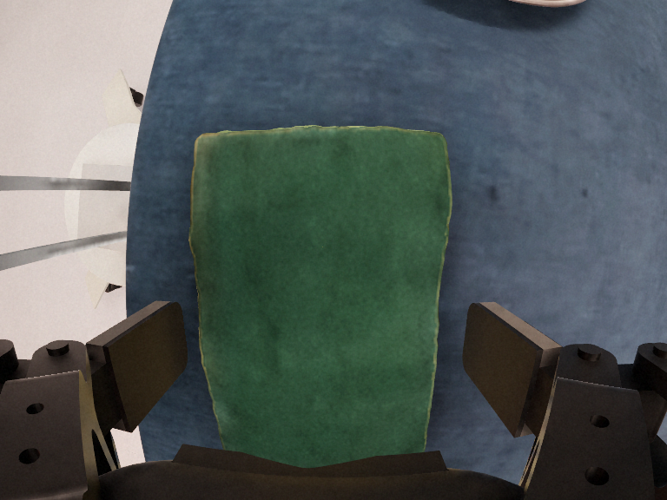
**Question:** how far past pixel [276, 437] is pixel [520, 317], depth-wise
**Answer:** about 25 mm

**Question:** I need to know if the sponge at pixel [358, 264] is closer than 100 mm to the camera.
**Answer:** yes

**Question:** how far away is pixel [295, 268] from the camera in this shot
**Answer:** about 84 mm

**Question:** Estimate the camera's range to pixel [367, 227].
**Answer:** about 82 mm

